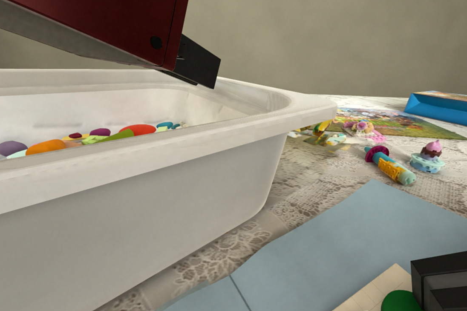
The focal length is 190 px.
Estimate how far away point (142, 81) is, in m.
0.297
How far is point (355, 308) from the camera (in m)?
0.090
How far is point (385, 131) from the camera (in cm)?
37.1
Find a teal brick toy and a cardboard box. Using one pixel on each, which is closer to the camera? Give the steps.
Teal brick toy: at (406, 176), depth ≈ 20.8 cm
Cardboard box: at (428, 102), depth ≈ 49.6 cm
Depths: 20.8 < 49.6
Closer to the camera: teal brick toy
